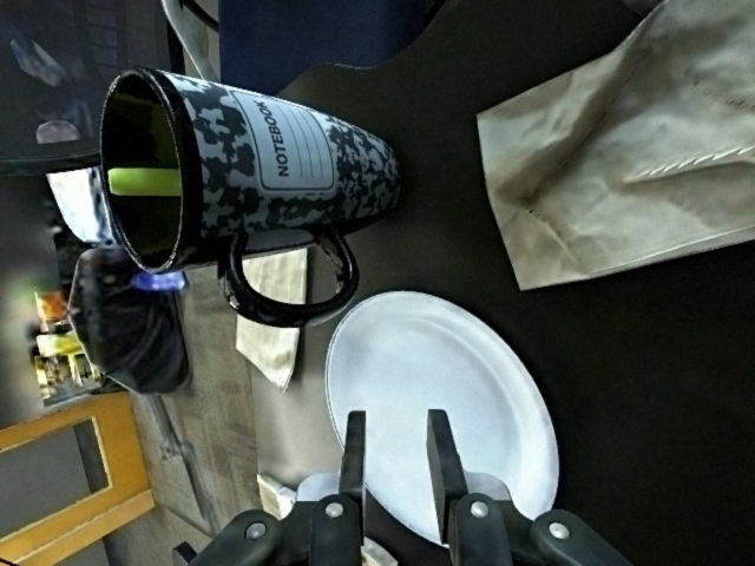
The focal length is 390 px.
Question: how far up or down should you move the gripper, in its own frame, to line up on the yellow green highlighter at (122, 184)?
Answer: Go 8.4 cm up.

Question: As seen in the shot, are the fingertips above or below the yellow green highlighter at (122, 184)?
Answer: In the shot, the fingertips are below the yellow green highlighter at (122, 184).

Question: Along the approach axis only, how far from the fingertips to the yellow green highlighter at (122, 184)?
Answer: Roughly 7.5 cm.

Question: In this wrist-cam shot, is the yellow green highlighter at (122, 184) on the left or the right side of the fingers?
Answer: Confirmed: left.

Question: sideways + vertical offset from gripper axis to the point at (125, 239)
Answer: You'd move 13.2 cm left and 5.7 cm up.

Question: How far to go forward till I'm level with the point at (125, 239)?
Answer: 7.0 cm along the approach axis.

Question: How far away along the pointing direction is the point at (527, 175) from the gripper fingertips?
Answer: 9.6 cm from the fingertips.

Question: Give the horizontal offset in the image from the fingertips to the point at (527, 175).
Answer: Estimate: 7.2 cm right.

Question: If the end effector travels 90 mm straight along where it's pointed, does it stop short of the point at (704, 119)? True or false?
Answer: False.

